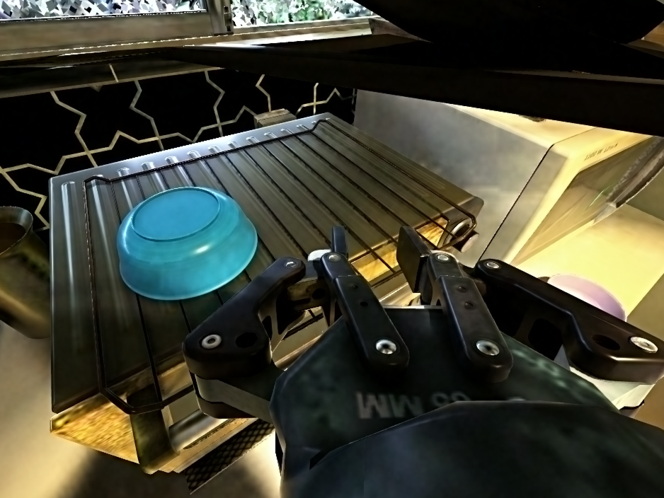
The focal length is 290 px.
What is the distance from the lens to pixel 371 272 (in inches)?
10.85

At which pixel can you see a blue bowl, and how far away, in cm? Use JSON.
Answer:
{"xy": [216, 246], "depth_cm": 21.4}

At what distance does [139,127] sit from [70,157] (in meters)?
0.11

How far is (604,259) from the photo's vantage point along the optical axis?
64.4 cm

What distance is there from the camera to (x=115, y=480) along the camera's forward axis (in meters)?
0.34

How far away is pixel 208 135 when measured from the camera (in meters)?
0.53

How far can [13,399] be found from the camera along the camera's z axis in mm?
386

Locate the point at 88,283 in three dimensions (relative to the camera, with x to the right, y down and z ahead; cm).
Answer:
(-20.1, 2.8, 22.7)

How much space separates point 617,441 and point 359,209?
277mm

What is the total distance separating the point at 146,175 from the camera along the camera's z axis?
0.34 metres

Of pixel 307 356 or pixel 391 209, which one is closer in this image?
pixel 307 356

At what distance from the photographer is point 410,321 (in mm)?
93

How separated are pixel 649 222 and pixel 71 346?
1.12 meters

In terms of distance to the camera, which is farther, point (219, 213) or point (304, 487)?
point (219, 213)

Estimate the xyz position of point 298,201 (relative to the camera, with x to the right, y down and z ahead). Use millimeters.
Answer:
(-38, -54, 317)

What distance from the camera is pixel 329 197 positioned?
0.33 m

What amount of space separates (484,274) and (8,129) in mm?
593

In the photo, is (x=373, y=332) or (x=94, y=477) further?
(x=94, y=477)
